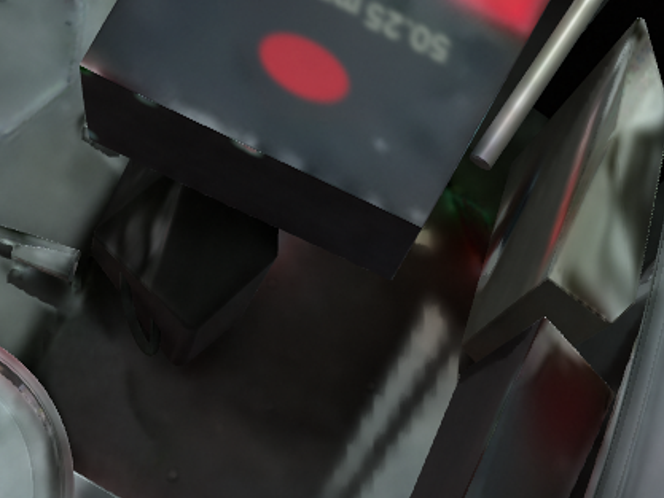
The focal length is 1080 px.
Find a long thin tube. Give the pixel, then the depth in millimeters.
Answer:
(499, 126), 350 millimeters

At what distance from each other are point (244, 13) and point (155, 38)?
30 mm

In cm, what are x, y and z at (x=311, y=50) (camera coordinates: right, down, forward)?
(-0.7, -6.5, 35.1)

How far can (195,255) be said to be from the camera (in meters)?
0.40

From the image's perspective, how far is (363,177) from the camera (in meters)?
0.34

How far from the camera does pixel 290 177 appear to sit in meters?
0.34

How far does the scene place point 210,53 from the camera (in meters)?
0.34

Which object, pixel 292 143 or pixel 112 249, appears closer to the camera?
pixel 292 143

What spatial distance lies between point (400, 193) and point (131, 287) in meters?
0.14

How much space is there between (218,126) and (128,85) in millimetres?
31

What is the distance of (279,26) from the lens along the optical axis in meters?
0.35

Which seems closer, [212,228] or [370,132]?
[370,132]

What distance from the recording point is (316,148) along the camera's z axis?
341 millimetres

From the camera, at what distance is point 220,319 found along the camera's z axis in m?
0.42

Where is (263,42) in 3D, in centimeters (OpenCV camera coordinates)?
(-2.2, -6.7, 34.9)

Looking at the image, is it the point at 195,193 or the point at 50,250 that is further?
the point at 50,250

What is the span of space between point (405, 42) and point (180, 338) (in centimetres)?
14.4

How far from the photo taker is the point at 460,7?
1.195 ft
